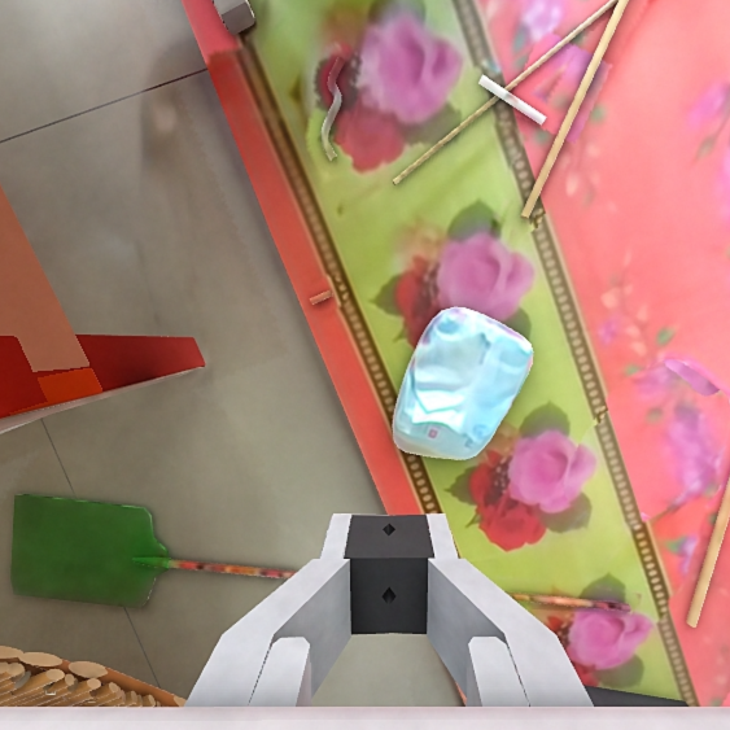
> how far do I still have to push forward to be even with the small bent rod
a. 54.0 cm
b. 26.3 cm
c. 111.0 cm
b. 26.3 cm
> What distance along the pointing axis separates the jaws from the folding stool located at (231,1)?
a. 15.8 cm
b. 24.4 cm
c. 37.7 cm
b. 24.4 cm
> tcp to the blue white package located at (472,368) along the approach axis, how far
a. 22.6 cm
b. 40.1 cm
a. 22.6 cm
> Report the folding stool located at (231,1)'s offset above or below the gripper's aim line in the gripper's frame.
a. down by 34.8 cm
b. up by 34.8 cm
b. up by 34.8 cm
